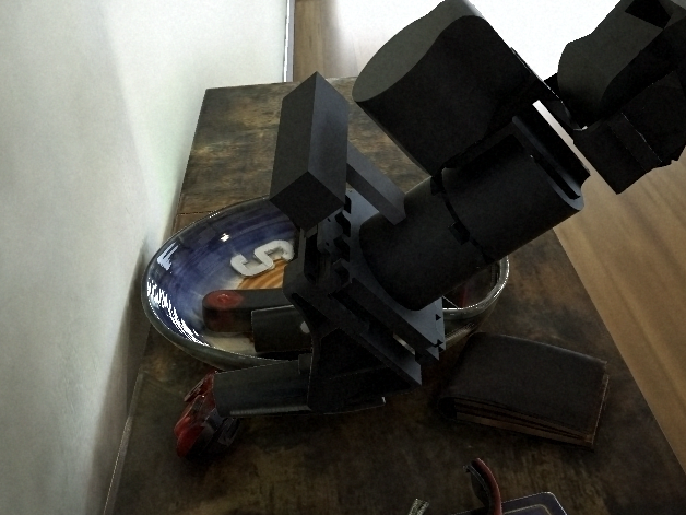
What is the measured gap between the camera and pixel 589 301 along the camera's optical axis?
0.76m

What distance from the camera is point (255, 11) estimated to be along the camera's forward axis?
2.30 m

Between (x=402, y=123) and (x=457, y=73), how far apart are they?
3.3 centimetres

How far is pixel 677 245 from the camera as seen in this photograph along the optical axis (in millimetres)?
2354

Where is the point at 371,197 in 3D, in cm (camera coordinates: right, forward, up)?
(1.5, 48.6, 3.0)

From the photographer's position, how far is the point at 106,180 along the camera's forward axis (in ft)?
2.22

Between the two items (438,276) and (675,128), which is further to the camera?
(438,276)

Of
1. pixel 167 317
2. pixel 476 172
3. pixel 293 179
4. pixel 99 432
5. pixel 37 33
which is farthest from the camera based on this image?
pixel 167 317

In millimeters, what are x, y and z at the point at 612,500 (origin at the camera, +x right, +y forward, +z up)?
(158, 567, -142)

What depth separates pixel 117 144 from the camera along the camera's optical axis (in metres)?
0.72

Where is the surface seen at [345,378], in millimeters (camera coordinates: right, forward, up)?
(2, 556, -70)

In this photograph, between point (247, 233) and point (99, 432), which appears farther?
point (247, 233)

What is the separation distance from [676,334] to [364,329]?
167.2cm

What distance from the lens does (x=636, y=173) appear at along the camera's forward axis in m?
0.45

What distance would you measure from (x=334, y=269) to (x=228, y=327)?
25.3 cm

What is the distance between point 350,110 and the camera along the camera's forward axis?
1.18 metres

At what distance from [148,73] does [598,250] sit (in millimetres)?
1691

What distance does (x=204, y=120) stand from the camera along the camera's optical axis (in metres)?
1.18

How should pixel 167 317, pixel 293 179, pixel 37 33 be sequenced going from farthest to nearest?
pixel 167 317 → pixel 37 33 → pixel 293 179

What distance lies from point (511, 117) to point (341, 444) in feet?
0.89

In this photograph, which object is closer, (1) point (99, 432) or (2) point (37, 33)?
(2) point (37, 33)

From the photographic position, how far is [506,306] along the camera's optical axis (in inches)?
29.97

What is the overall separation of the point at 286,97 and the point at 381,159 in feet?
1.75
